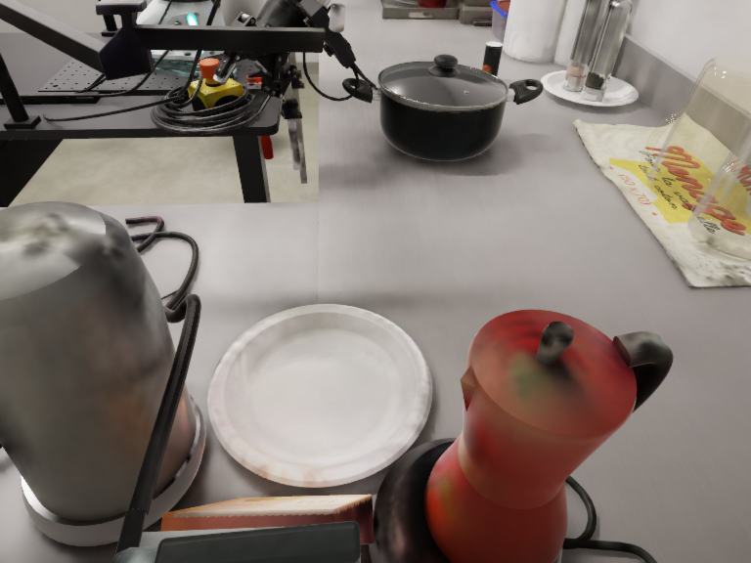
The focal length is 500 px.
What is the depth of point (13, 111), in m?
0.917
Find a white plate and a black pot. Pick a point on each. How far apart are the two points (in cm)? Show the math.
White plate: at (287, 377), depth ≈ 56.2 cm
Black pot: at (435, 140), depth ≈ 90.9 cm
Offset in the image plane ≈ 41.6 cm
Depth offset = 90.9 - 56.2 = 34.7 cm
Straight-line distance = √(offset in the image plane² + depth offset²) = √(41.6² + 34.7²) = 54.2 cm
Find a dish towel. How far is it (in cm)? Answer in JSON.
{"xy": [655, 210], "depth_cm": 84.4}
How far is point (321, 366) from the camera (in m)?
0.576
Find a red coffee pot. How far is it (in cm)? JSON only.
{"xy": [540, 386], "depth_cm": 27.9}
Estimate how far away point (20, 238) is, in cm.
30.3
